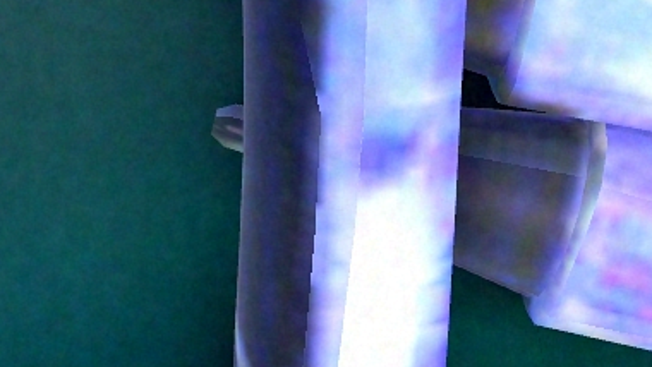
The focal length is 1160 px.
Could you check if the point at [361, 342] is closer to the camera than 20 centimetres? (Y/N)
Answer:
Y.
i need the depth for the point at [424, 234]
Round it.
Answer:
9 centimetres.
Give me the range from the camera to the point at [306, 66]. Round it.
Answer:
8 centimetres.
